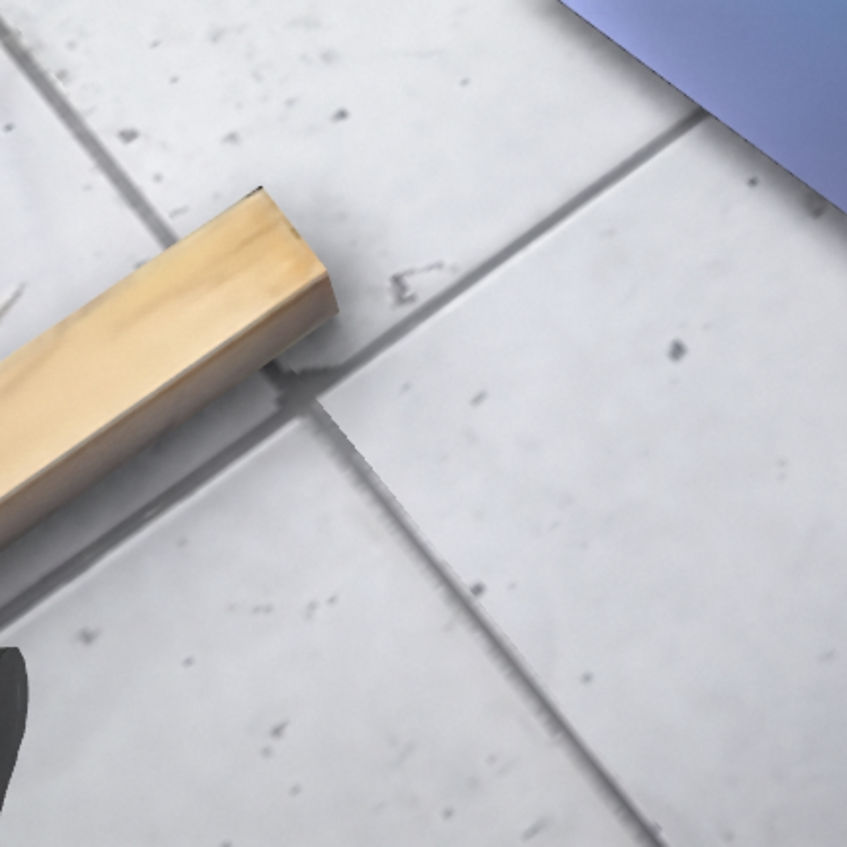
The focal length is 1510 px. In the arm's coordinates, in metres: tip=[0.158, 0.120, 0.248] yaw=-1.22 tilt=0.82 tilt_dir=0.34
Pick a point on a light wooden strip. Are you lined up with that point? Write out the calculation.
Light wooden strip: pixel (61, 412)
Going straight down, the gripper lands at: (500, 816)
Error right in the image ≈ -0.099 m
Error up in the image ≈ 0.086 m
Image right, in the arm's axes = (cos(yaw), sin(yaw)) = (cos(-1.22), sin(-1.22)) = (0.344, -0.939)
Image up, in the arm's axes = (-sin(yaw), cos(yaw)) = (0.939, 0.344)
Move = error right × image right + error up × image up = -0.099 × (0.344, -0.939) + 0.086 × (0.939, 0.344) = (0.047, 0.123) m
New position = tip + move = (0.158, 0.120) + (0.047, 0.123) = (0.205, 0.243) m
Length of the move = √(0.047² + 0.123²) = 0.132 m
Lined up (within 0.02 m)? 0.132 ≥ 0.02, so no
